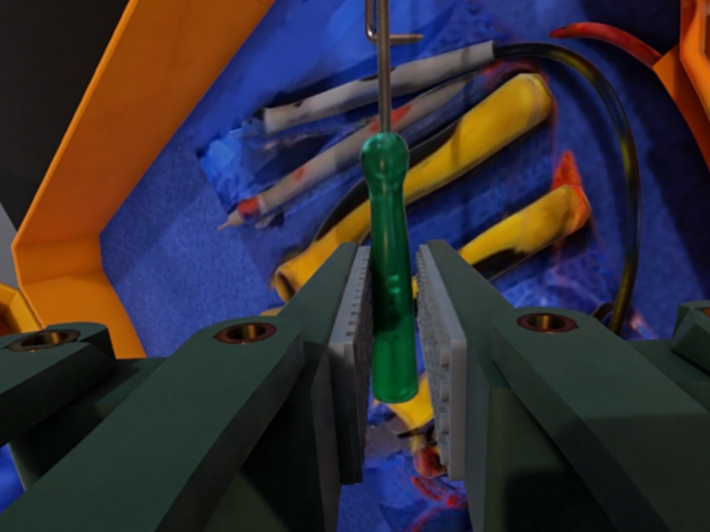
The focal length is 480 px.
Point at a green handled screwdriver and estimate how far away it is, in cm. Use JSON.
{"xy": [395, 362], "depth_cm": 12.4}
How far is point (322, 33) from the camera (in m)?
0.183
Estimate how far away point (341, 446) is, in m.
0.064
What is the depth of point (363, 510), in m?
0.258
